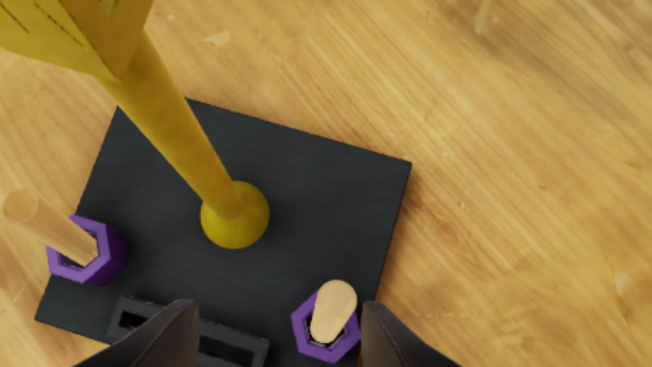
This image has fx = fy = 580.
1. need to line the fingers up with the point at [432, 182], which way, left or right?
right
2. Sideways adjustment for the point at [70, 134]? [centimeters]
11.1 cm left
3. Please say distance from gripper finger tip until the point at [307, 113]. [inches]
6.4 in
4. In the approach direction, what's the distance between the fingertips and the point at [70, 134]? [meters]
0.143 m
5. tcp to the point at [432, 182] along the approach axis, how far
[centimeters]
12.0 cm
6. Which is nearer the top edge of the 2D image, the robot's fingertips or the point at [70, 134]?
the point at [70, 134]
